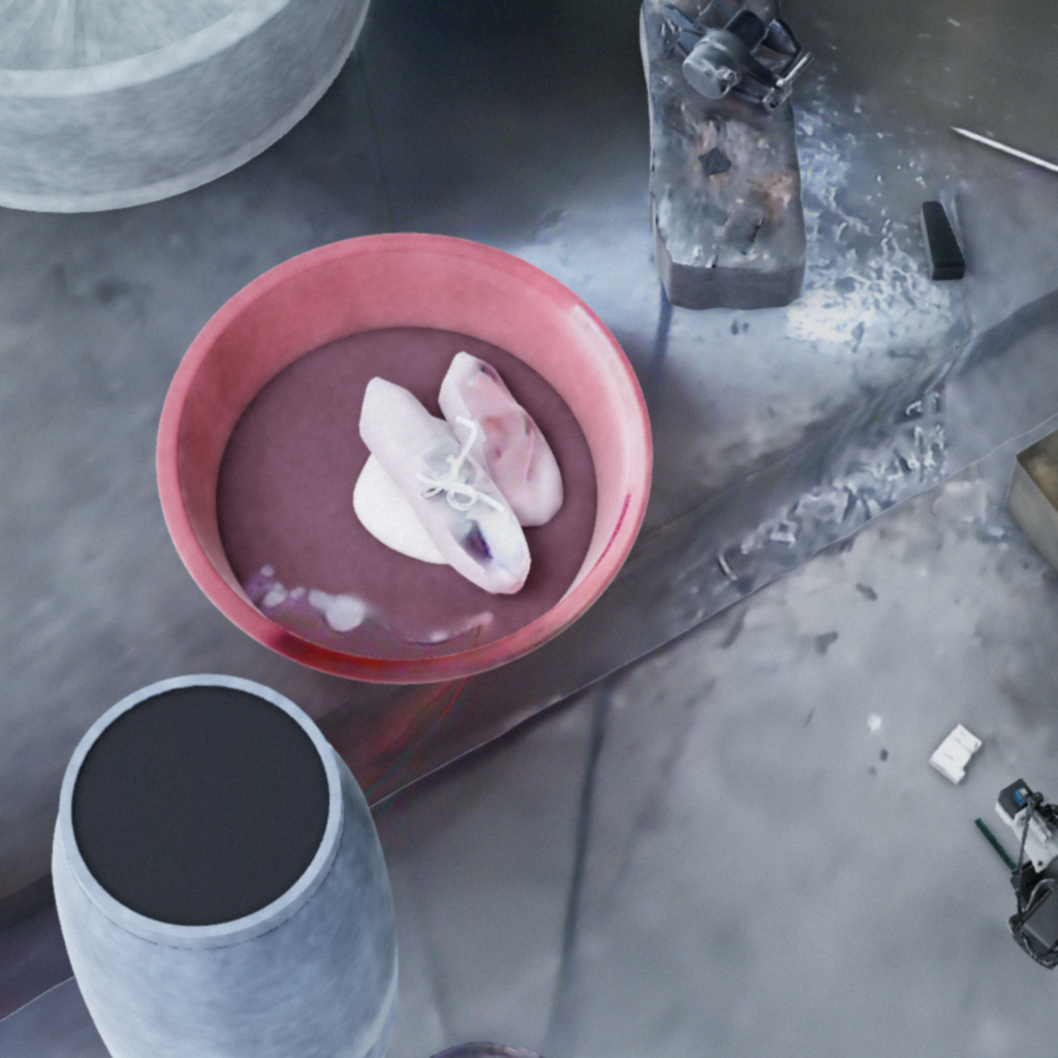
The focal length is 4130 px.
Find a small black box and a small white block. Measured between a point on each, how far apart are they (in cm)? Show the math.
Small black box: at (942, 237), depth ~ 472.1 cm
Small white block: at (959, 746), depth ~ 448.3 cm
Difference in the image plane ~ 56.9 cm
Depth difference = 472.1 - 448.3 = 23.8 cm
Total distance = sqrt(difference in the image plane**2 + depth difference**2) = sqrt(56.9**2 + 23.8**2) = 61.7 cm
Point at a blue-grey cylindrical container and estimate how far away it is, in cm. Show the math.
Location: (230, 900)
Opposite edges: (51, 865), (386, 865)
Apparent size = 386 - 51 = 335 px
True size ~ 31.9 cm
Depth = focal length * true size / apparent size = 4130 * 31.9 / 335 = 393.3 cm
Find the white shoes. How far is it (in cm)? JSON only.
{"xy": [508, 464], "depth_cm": 453.9}
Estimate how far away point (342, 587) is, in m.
4.517
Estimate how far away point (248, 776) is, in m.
3.817
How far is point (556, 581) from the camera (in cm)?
452.0
